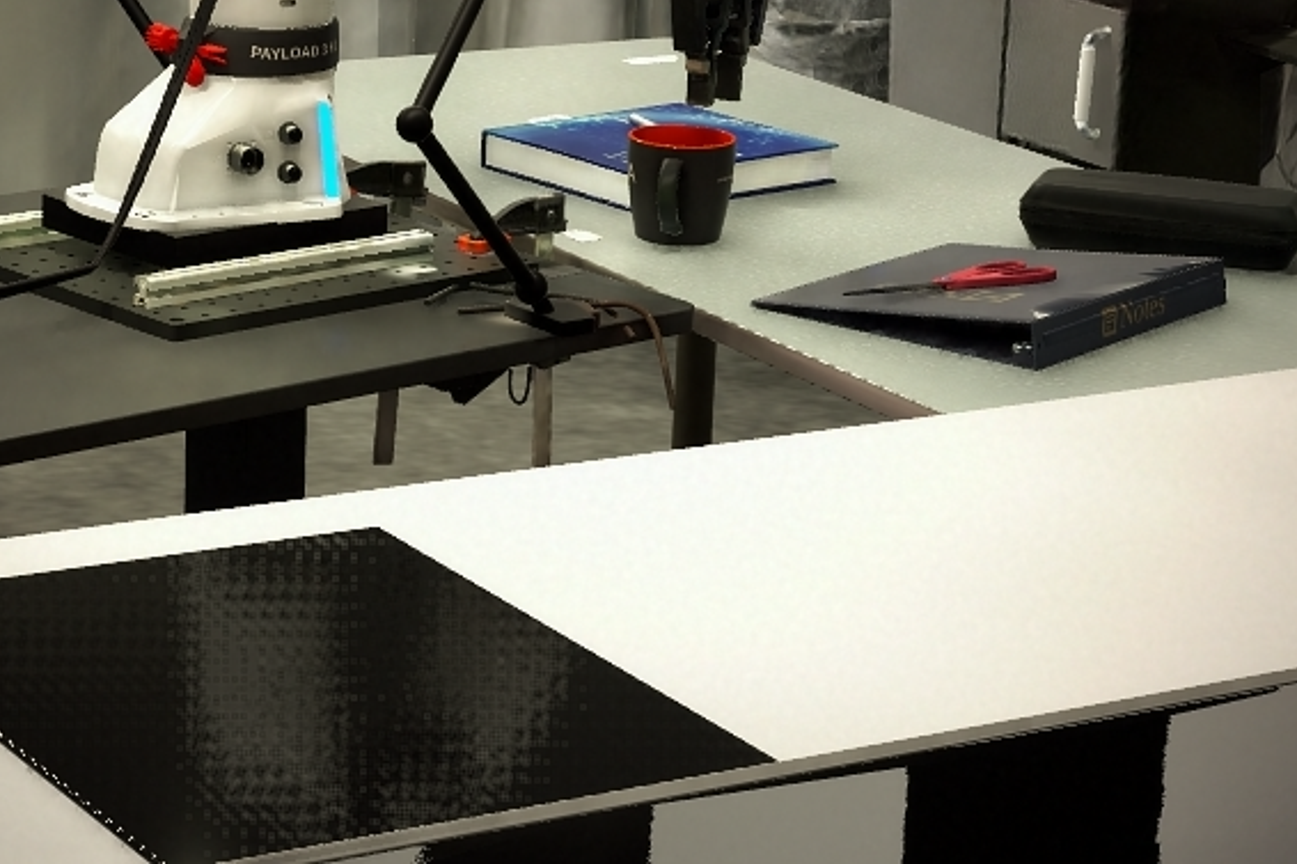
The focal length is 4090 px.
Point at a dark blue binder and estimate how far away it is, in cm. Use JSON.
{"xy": [1121, 308], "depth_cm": 310.6}
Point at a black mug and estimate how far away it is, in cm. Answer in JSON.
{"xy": [681, 186], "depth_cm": 332.1}
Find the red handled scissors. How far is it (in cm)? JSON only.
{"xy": [977, 276], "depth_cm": 316.1}
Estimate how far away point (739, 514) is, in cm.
220.5
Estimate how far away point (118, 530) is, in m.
2.127
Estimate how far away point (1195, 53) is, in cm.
516.1
